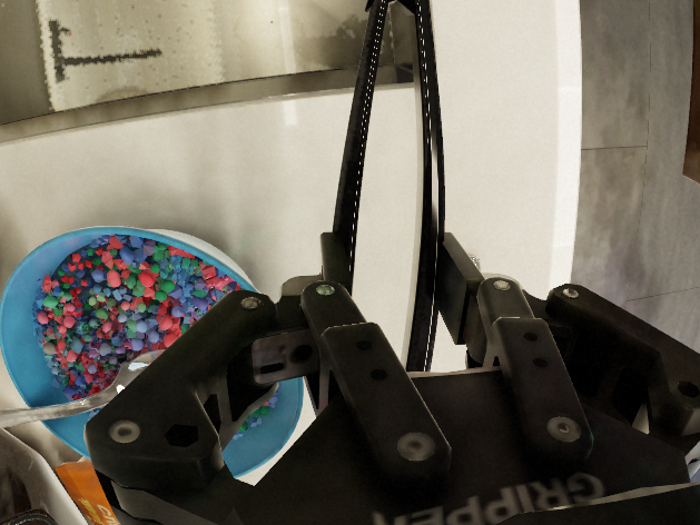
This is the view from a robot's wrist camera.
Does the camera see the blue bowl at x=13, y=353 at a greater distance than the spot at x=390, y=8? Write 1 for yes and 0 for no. 0
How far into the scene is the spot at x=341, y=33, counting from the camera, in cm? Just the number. 39.1
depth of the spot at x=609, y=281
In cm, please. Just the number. 133.0
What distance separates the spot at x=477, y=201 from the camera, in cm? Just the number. 28.2
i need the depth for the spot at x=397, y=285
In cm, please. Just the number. 30.3
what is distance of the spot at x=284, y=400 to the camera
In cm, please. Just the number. 27.3
